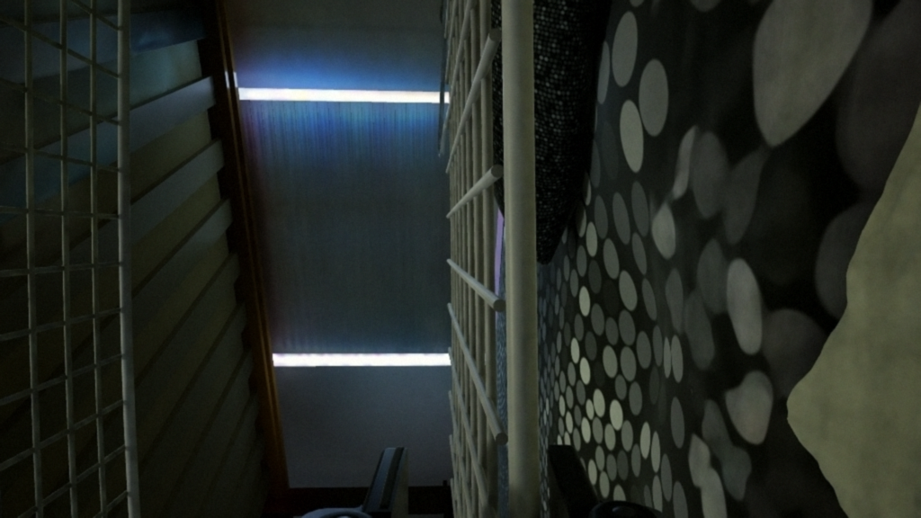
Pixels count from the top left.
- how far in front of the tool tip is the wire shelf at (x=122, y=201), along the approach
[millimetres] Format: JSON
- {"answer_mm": 205}
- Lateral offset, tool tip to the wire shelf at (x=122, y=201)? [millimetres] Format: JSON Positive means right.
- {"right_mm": -199}
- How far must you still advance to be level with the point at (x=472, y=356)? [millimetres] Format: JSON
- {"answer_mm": 55}
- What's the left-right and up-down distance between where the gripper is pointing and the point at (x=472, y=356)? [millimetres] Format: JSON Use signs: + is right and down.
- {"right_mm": 0, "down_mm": -21}
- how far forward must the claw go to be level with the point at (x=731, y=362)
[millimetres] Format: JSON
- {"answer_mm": 199}
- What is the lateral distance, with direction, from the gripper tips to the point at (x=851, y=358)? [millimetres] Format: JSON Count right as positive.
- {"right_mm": 132}
